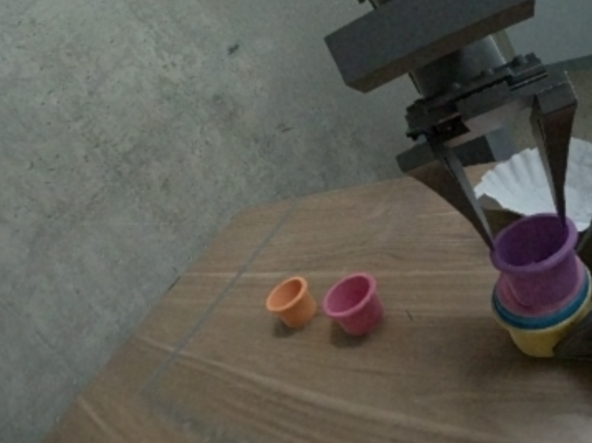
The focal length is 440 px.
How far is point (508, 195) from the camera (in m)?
0.46
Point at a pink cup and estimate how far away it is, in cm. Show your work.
Pixel: (358, 314)
Edge pixels: (338, 322), (375, 285)
Apparent size = √((375 − 338)² + (322 − 285)²) = 52 px
Physical size ≈ 5.5 cm
Depth = focal length × physical size / apparent size = 440 × 5.5 / 52 = 46.5 cm
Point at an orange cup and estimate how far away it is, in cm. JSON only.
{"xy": [281, 300], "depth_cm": 56.5}
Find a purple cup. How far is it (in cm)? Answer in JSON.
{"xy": [549, 280], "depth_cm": 24.8}
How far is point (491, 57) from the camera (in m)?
0.20
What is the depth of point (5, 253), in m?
0.73
